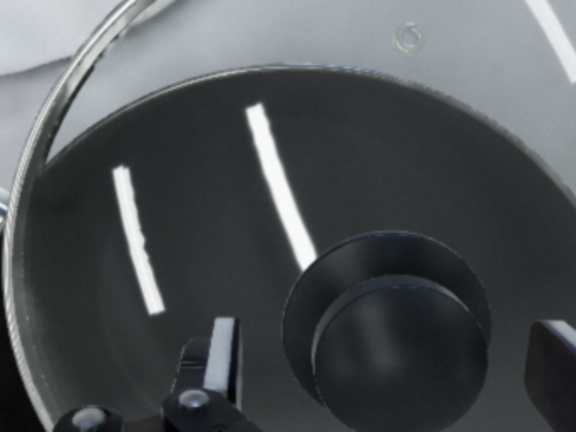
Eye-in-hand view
Compute the depth of point x=352, y=265 in camera coordinates. approximately 176 mm
what is distance of point x=71, y=71 to the camera approximately 183 mm
Estimate depth: point x=375, y=417. approximately 164 mm
Estimate, in the real 3D scene, the distance from point x=437, y=275 to point x=375, y=417. approximately 43 mm
Does the camera see point x=488, y=300 from a shorter distance than point x=27, y=19? Yes or no? yes
For this image, determine the depth of point x=437, y=275. approximately 177 mm
Compute the depth of point x=396, y=253 in camera coordinates. approximately 176 mm
